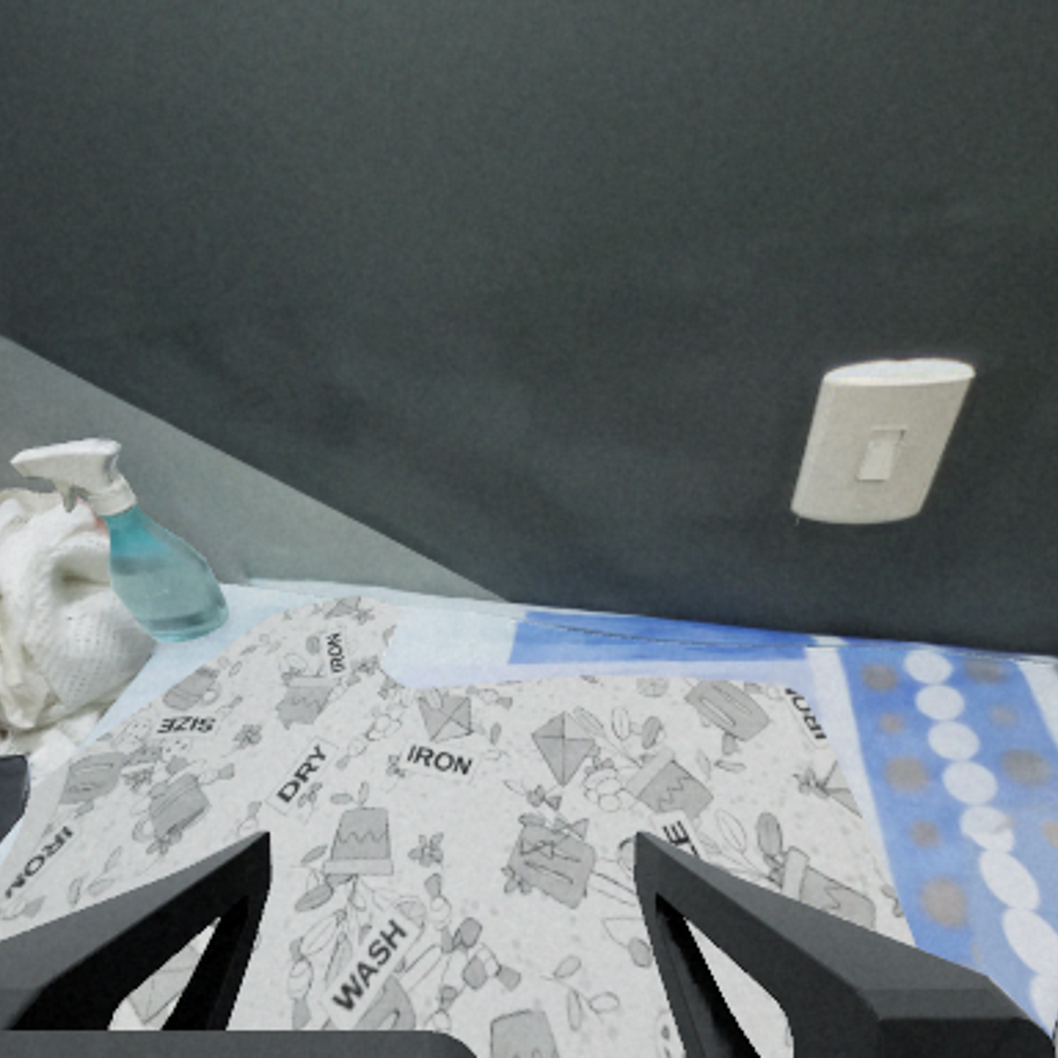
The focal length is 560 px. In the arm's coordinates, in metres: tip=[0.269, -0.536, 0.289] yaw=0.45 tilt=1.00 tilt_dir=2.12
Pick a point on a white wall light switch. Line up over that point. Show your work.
White wall light switch: at (866, 417)
Going straight down, the gripper lands at: (526, 1051)
Offset right in the image ≈ 0.255 m
Offset up in the image ≈ 0.266 m
Image right, in the arm's axes = (cos(yaw), sin(yaw)) = (cos(0.45), sin(0.45)) = (0.900, 0.435)
Image up, in the arm's axes = (-sin(yaw), cos(yaw)) = (-0.435, 0.900)
Move = offset right * image right + offset up * image up = 0.255 * (0.900, 0.435) + 0.266 * (-0.435, 0.900) = (0.114, 0.350) m
Target = tip + move = (0.269, -0.536) + (0.114, 0.350) = (0.383, -0.186) m
Distance to move = sqrt(0.114^2 + 0.350^2) = 0.368 m
Lined up before the move (within 0.02 m)? 0.368 >= 0.02, so no
